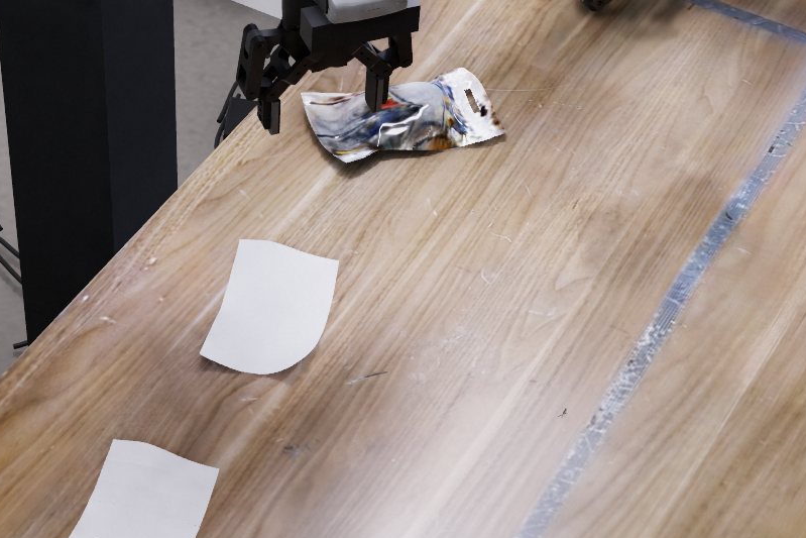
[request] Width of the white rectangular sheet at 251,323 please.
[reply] 10 centimeters
